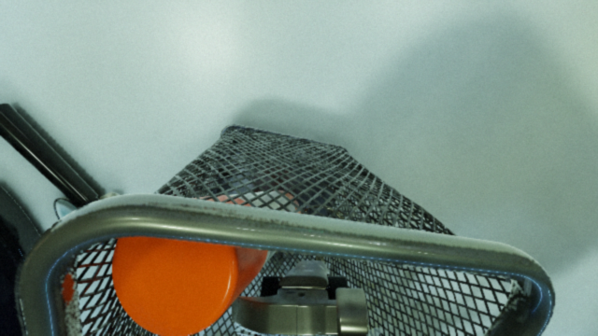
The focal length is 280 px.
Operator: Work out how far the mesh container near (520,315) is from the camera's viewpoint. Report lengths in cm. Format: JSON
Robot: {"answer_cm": 6.0}
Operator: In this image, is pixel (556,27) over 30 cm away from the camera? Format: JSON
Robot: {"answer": false}
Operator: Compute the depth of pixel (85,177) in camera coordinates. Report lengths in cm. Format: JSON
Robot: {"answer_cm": 14.7}
